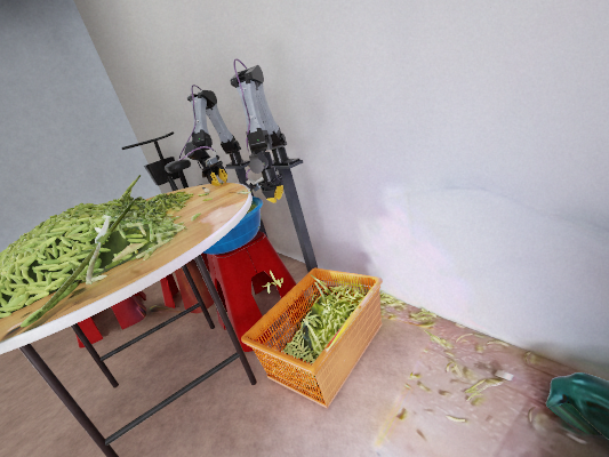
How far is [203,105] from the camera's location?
1.507 meters

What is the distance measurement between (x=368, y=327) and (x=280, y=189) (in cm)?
68.3

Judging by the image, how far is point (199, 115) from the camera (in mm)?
1476

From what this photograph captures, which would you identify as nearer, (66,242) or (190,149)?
(66,242)

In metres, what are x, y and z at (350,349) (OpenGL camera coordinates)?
(0.172, -0.461, -1.208)

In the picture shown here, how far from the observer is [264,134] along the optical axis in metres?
1.210

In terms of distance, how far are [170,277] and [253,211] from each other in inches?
44.56

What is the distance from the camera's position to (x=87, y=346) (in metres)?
1.369

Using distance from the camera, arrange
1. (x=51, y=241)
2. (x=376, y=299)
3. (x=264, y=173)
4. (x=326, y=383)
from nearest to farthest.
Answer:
(x=51, y=241)
(x=326, y=383)
(x=264, y=173)
(x=376, y=299)

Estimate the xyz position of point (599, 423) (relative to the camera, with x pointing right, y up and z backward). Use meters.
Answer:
(0.725, -0.482, -0.812)

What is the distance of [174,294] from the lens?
2.192 m

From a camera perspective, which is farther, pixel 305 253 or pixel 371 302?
pixel 305 253

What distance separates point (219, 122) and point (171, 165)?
107.7 cm

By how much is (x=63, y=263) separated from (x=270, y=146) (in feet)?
2.558

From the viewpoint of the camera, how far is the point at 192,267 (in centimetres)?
188.0

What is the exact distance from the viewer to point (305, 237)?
5.195 feet

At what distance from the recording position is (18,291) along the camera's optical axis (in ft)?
2.341

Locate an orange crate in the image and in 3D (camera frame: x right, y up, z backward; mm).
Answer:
(330, 376), at (91, -524, -1111)
